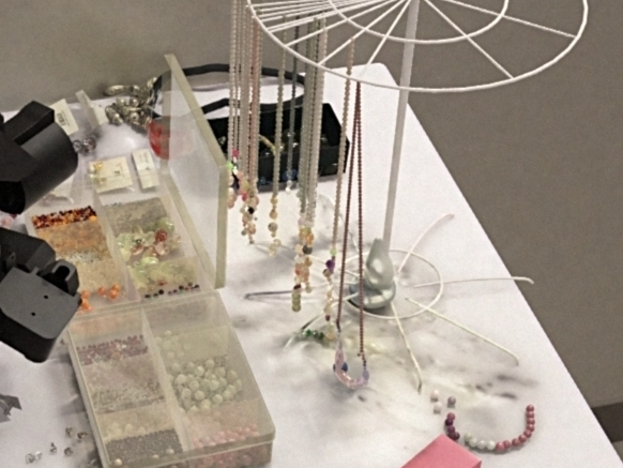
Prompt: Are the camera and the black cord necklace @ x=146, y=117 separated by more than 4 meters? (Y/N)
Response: N.

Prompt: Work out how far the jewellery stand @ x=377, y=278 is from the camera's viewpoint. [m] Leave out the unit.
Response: 1.3

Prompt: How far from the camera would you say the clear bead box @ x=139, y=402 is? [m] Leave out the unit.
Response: 1.2

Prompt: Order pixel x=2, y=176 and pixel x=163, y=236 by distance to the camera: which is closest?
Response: pixel x=2, y=176

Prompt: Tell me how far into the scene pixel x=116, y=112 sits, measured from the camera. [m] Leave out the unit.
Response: 1.5

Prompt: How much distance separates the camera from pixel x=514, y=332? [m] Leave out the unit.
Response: 1.4

